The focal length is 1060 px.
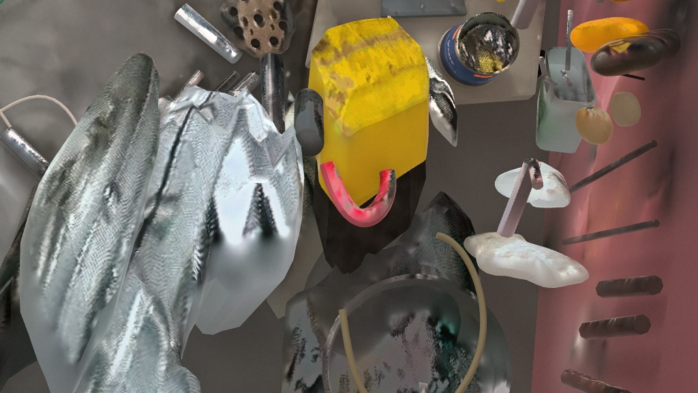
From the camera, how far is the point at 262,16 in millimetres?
1687

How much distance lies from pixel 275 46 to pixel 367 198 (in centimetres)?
32.4

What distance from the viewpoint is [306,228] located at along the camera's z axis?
61.65 inches

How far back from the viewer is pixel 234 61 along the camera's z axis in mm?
1666

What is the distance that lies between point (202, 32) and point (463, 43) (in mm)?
411

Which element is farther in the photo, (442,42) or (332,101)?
(442,42)

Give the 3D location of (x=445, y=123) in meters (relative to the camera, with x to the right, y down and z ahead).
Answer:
(0.143, -0.108, 1.574)

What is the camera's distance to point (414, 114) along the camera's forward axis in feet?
4.948

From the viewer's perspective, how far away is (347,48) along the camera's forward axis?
1.498 m

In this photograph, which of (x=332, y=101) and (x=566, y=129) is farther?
(x=566, y=129)

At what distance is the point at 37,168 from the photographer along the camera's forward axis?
1531 millimetres

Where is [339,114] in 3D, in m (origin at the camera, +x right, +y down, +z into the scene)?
(-0.013, -0.112, 1.451)

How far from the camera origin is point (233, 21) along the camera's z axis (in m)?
1.673

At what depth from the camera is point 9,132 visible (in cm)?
153.6

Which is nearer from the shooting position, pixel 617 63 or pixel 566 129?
pixel 617 63

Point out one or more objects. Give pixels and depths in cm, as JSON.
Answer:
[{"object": "blue grease tin", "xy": [468, 63], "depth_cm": 153.5}, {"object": "pale green container", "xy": [568, 96], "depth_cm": 158.0}, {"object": "yellow container", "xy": [371, 109], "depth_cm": 147.4}]

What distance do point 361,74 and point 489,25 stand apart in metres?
0.211

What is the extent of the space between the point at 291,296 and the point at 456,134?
1.118ft
